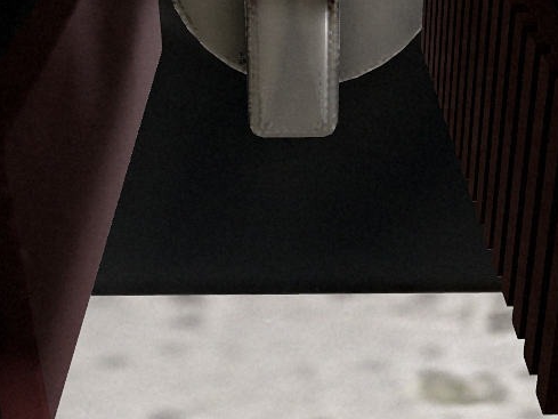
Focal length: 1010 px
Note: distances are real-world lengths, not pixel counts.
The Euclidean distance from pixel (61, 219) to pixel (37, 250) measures 0.7 centimetres.
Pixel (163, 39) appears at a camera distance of 17.4 centimetres.
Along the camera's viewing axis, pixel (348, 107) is 18.0 centimetres out.
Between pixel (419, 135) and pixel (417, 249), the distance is 2.4 centimetres.
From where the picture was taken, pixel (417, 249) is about 19.5 centimetres away.
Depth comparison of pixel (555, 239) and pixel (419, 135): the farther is pixel (419, 135).
